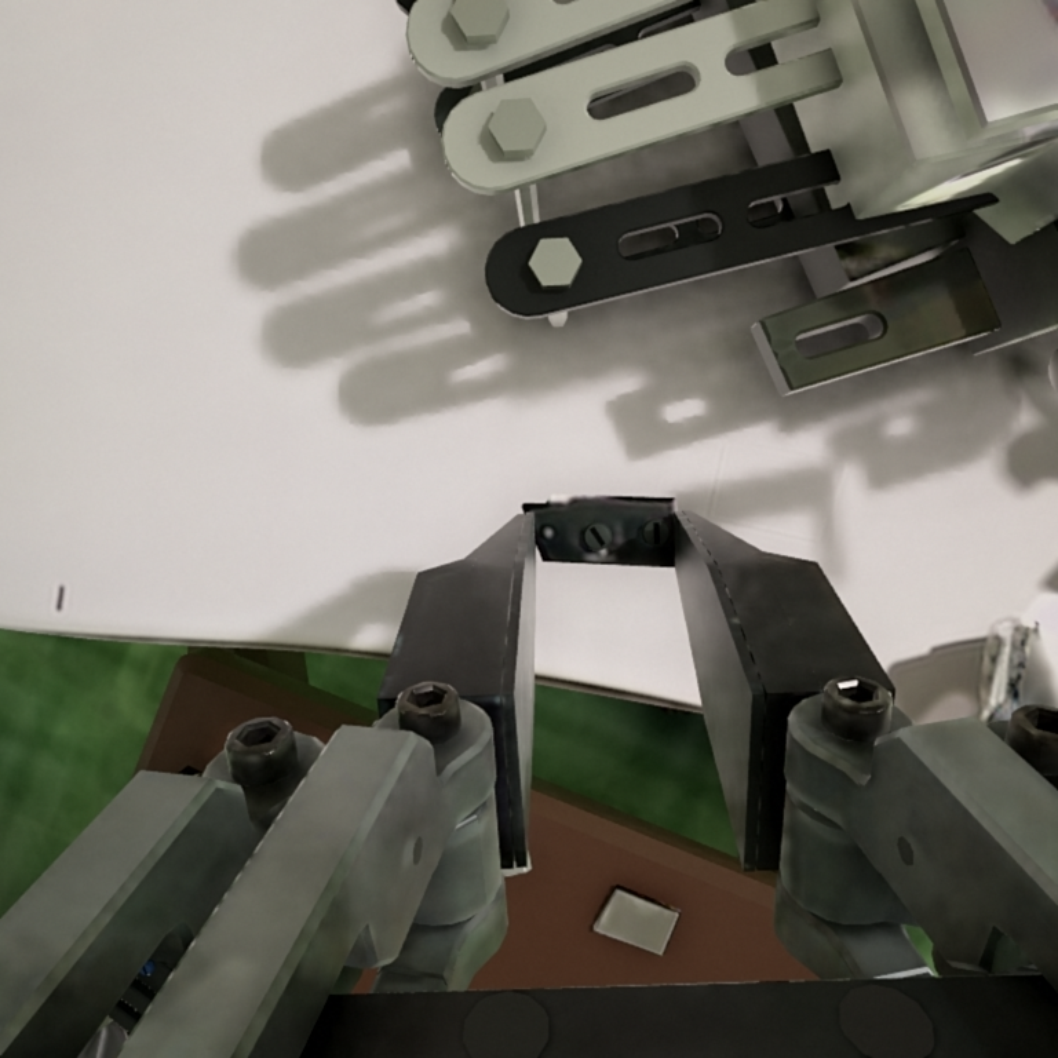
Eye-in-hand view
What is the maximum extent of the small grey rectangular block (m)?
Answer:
0.023
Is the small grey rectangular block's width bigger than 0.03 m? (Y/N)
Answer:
N
